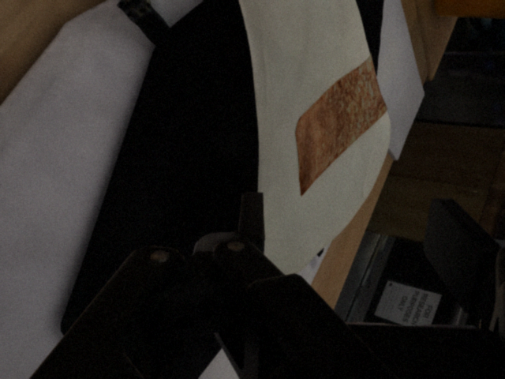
Question: how far do my fingers have to go to hit pixel (181,248), each way
Options: right by 7.2 centimeters / down by 5.6 centimeters / forward by 7.3 centimeters | left by 7.2 centimeters / up by 5.6 centimeters / forward by 7.3 centimeters | left by 7.2 centimeters / down by 5.6 centimeters / forward by 7.3 centimeters | right by 7.2 centimeters / up by 5.6 centimeters / forward by 7.3 centimeters
Answer: left by 7.2 centimeters / down by 5.6 centimeters / forward by 7.3 centimeters

Question: What's the left-right, up-down, front-back correction to get the jaws on pixel (245,9)?
Options: left by 3.6 centimeters / down by 6.6 centimeters / forward by 5.8 centimeters | right by 3.6 centimeters / up by 6.6 centimeters / forward by 5.8 centimeters | left by 3.6 centimeters / up by 6.6 centimeters / forward by 5.8 centimeters | right by 3.6 centimeters / down by 6.6 centimeters / forward by 5.8 centimeters
Answer: left by 3.6 centimeters / up by 6.6 centimeters / forward by 5.8 centimeters

Question: left or right for pixel (236,16)
Options: right | left
Answer: left

Question: How far to go forward till I'm level with pixel (236,16)?
Options: 12.1 centimeters | 26.5 centimeters
Answer: 12.1 centimeters

